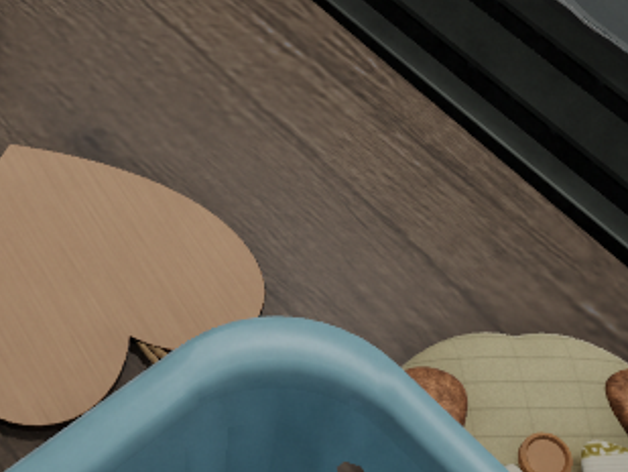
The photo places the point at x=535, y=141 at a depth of 11.4 inches.
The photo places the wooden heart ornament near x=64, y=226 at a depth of 9.6 inches.
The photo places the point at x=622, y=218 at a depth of 10.9 inches.
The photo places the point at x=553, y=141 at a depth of 11.8 inches.
